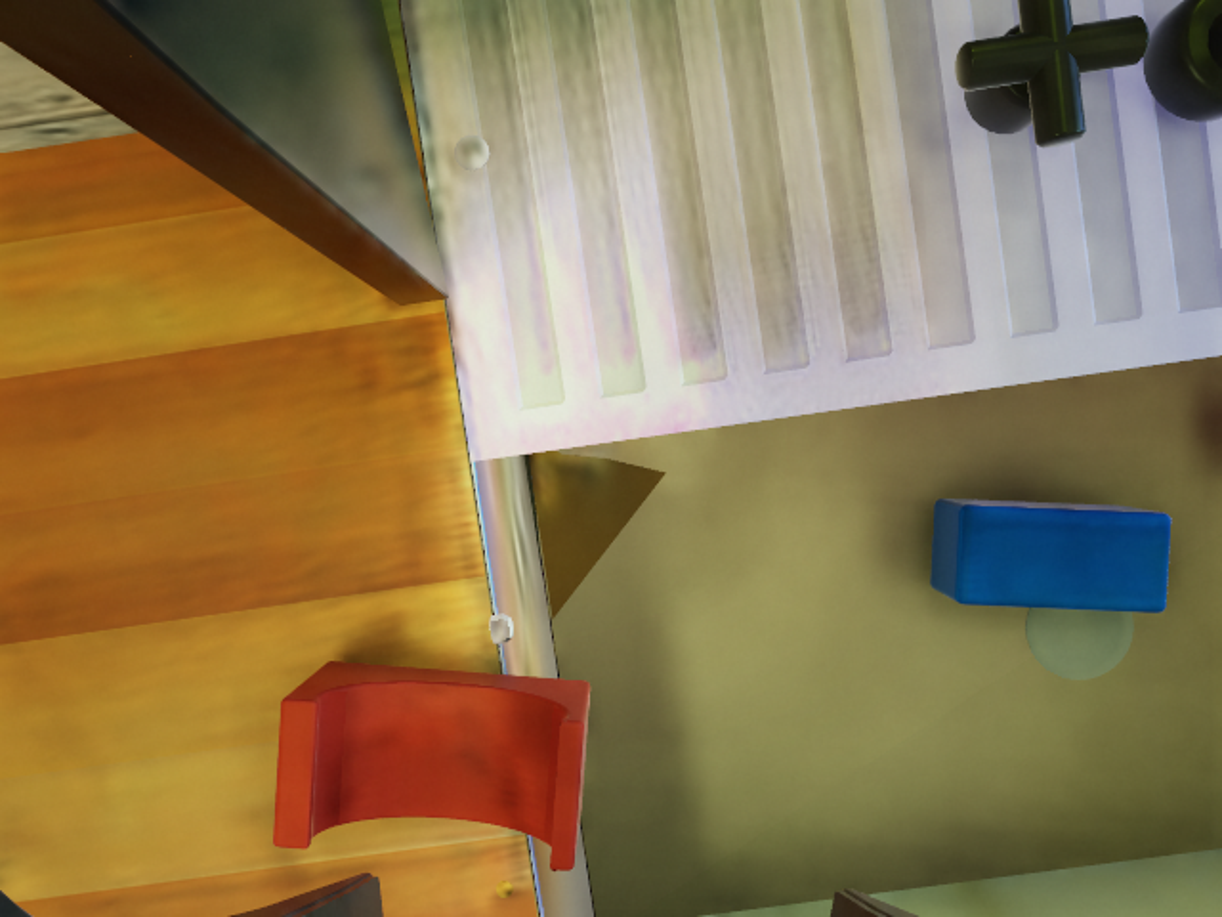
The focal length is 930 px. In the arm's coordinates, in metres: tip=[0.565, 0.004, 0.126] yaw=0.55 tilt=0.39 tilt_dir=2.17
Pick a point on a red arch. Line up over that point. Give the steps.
Red arch: pixel (426, 719)
Where the gripper would land: (619, 664)
Error right in the picture ≈ -0.040 m
Error up in the picture ≈ 0.015 m (measured parallel to the ground, though from here the point appears below the landing spot)
Picture right, in the arm's axes = (cos(yaw), sin(yaw)) = (cos(0.55), sin(0.55)) = (0.853, 0.523)
Picture up, in the arm's axes = (-sin(yaw), cos(yaw)) = (-0.523, 0.853)
Move = error right × picture right + error up × picture up = -0.040 × (0.853, 0.523) + 0.015 × (-0.523, 0.853) = (-0.042, -0.008) m
New position = tip + move = (0.565, 0.004) + (-0.042, -0.008) = (0.523, -0.004) m
Length of the move = √((-0.042)² + (-0.008)²) = 0.043 m
Lined up already (within 0.02 m)? 0.043 ≥ 0.02, so no
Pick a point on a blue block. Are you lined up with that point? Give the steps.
Blue block: pixel (1093, 577)
Where the gripper would land: (619, 664)
Error right in the picture ≈ 0.136 m
Error up in the picture ≈ 0.038 m
Picture right, in the arm's axes = (cos(yaw), sin(yaw)) = (cos(0.55), sin(0.55)) = (0.853, 0.523)
Picture up, in the arm's axes = (-sin(yaw), cos(yaw)) = (-0.523, 0.853)
Move = error right × picture right + error up × picture up = 0.136 × (0.853, 0.523) + 0.038 × (-0.523, 0.853) = (0.096, 0.104) m
New position = tip + move = (0.565, 0.004) + (0.096, 0.104) = (0.661, 0.108) m
Length of the move = √(0.096² + 0.104²) = 0.142 m
Lined up (within 0.02 m)? 0.142 ≥ 0.02, so no
